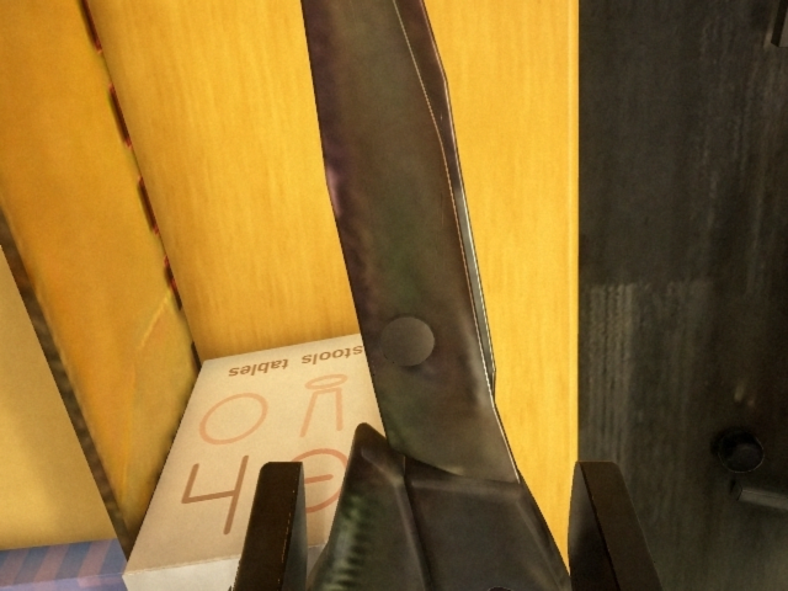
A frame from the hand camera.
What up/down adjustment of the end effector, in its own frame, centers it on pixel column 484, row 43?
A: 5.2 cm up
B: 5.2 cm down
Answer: A: 5.2 cm up
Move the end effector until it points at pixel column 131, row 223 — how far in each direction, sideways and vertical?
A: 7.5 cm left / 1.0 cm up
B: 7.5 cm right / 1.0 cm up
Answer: A: 7.5 cm left / 1.0 cm up
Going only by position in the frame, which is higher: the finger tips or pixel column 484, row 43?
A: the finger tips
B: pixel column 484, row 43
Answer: B: pixel column 484, row 43
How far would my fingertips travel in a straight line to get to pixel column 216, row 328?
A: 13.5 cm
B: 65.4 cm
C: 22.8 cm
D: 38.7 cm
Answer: A: 13.5 cm
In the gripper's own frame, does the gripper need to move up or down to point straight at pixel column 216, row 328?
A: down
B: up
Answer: A: down
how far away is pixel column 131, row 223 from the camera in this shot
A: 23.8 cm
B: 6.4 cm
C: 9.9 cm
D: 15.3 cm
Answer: A: 23.8 cm
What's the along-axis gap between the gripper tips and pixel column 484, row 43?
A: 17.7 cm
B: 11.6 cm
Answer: B: 11.6 cm
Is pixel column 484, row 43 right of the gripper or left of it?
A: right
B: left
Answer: A: right
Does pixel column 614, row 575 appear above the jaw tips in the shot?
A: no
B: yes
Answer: A: no
